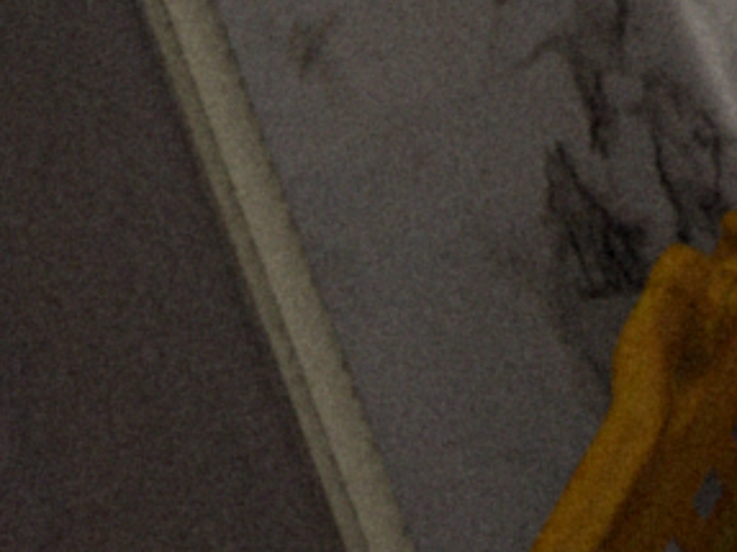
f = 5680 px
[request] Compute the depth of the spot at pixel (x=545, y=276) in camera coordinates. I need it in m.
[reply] Approximately 1.33 m.
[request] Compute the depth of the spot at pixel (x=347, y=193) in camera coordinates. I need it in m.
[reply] Approximately 1.35 m.
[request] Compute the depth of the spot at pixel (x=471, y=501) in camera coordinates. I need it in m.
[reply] Approximately 1.32 m.
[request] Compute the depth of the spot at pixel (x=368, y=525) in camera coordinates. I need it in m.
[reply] Approximately 1.33 m.
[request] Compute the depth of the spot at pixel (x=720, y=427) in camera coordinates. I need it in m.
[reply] Approximately 1.09 m.
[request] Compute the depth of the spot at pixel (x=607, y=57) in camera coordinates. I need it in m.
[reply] Approximately 1.35 m.
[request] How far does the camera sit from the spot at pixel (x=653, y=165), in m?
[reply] I'd say 1.34 m.
